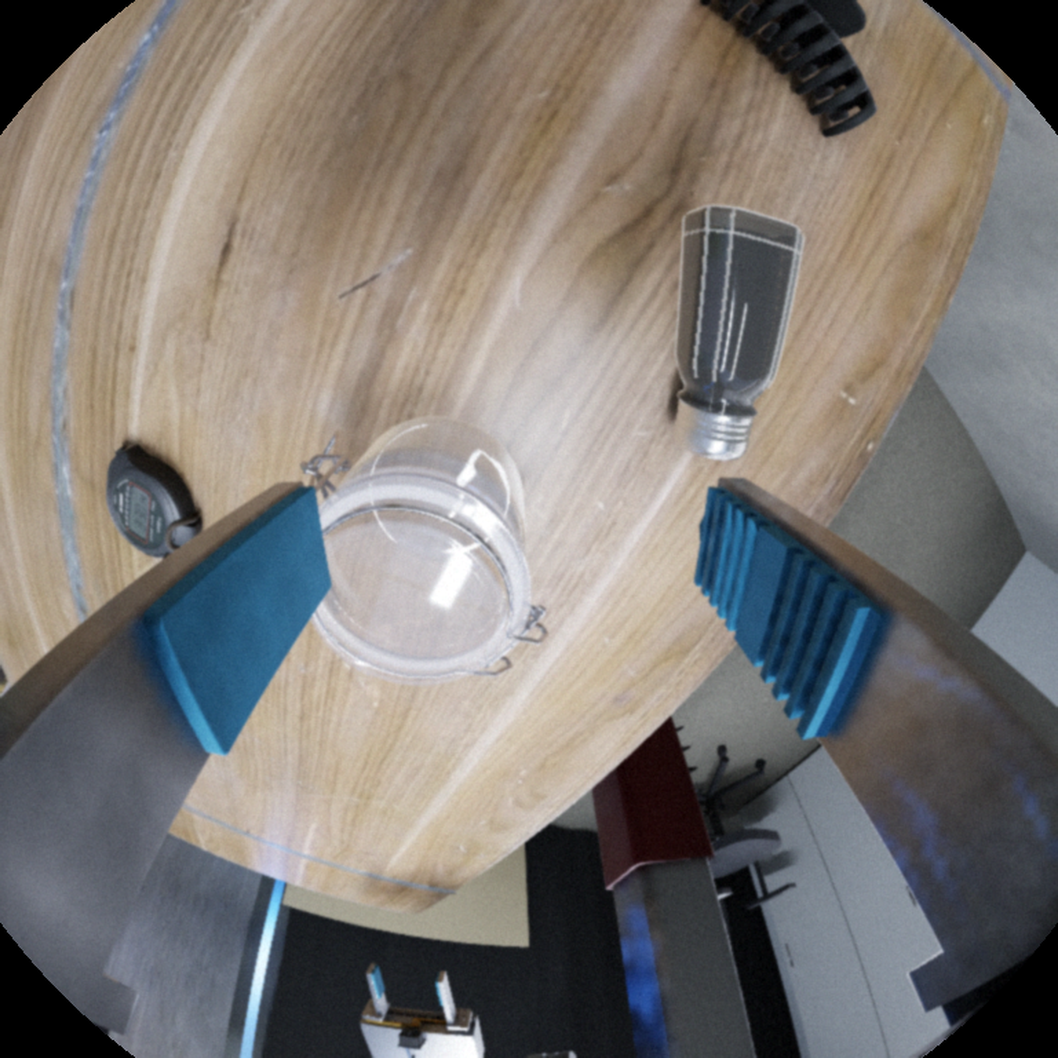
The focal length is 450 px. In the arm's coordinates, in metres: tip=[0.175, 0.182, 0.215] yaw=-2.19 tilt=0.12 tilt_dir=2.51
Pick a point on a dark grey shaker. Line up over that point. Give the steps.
Dark grey shaker: pixel (721, 273)
Where the gripper would land: (510, 396)
Error right in the image ≈ 0.073 m
Error up in the image ≈ 0.057 m
Image right, in the arm's axes = (cos(yaw), sin(yaw)) = (cos(-2.19), sin(-2.19)) = (-0.580, -0.814)
Image up, in the arm's axes = (-sin(yaw), cos(yaw)) = (0.814, -0.580)
Move = error right · image right + error up · image up = 0.073 · (-0.580, -0.814) + 0.057 · (0.814, -0.580) = (0.004, -0.092) m
Target = tip + move = (0.175, 0.182) + (0.004, -0.092) = (0.179, 0.090) m
Distance to move = √(0.004² + (-0.092)²) = 0.092 m
Lined up before moving (within 0.02 m)? 0.092 ≥ 0.02, so no
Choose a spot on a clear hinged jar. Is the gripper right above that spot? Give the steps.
Clear hinged jar: pixel (430, 617)
Where the gripper would land: (510, 396)
Error right in the image ≈ -0.026 m
Error up in the image ≈ -0.048 m
Image right, in the arm's axes = (cos(yaw), sin(yaw)) = (cos(-2.19), sin(-2.19)) = (-0.580, -0.814)
Image up, in the arm's axes = (-sin(yaw), cos(yaw)) = (0.814, -0.580)
Move = error right · image right + error up · image up = -0.026 · (-0.580, -0.814) + (-0.048) · (0.814, -0.580) = (-0.024, 0.049) m
Target = tip + move = (0.175, 0.182) + (-0.024, 0.049) = (0.151, 0.231) m
Distance to move = √((-0.024)² + 0.049²) = 0.055 m
Lined up (within 0.02 m)? 0.055 ≥ 0.02, so no
